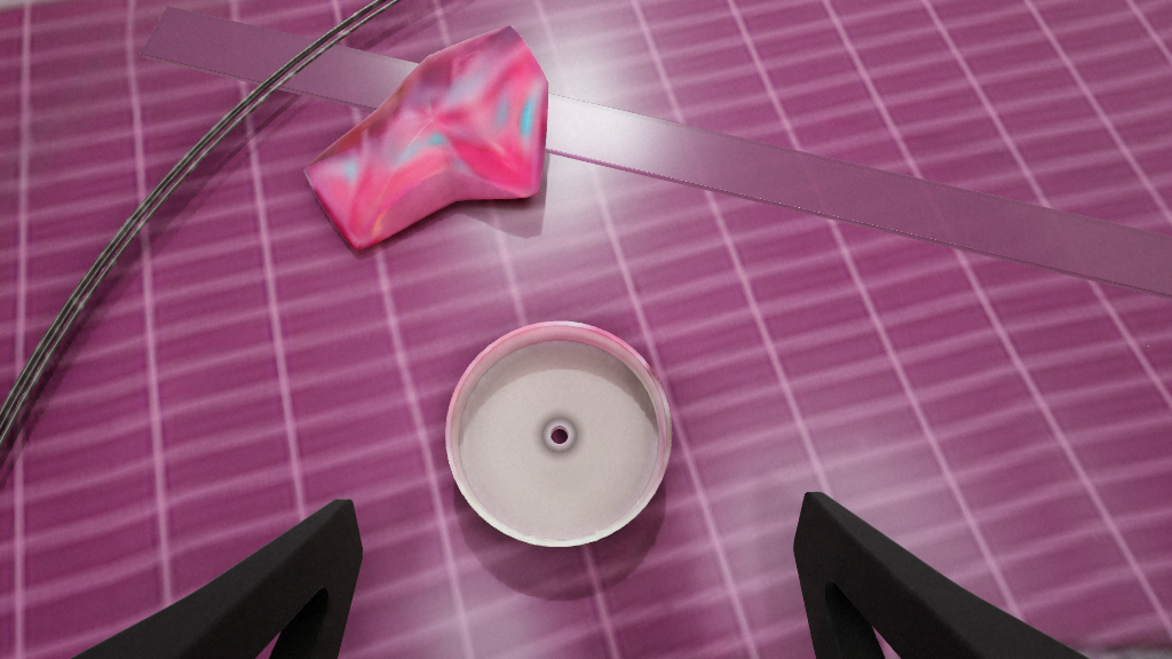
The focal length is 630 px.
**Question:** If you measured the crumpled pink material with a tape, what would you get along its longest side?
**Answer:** I'd say 71 millimeters.

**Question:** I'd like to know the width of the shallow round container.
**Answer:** Something like 52 millimeters.

